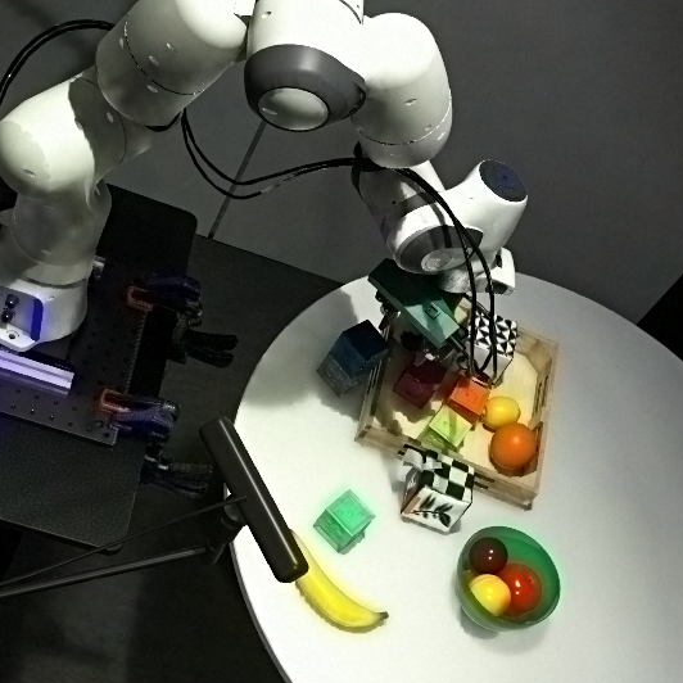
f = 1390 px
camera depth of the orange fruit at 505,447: 207 cm
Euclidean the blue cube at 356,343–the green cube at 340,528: 28 cm
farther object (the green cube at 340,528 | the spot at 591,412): the spot at 591,412
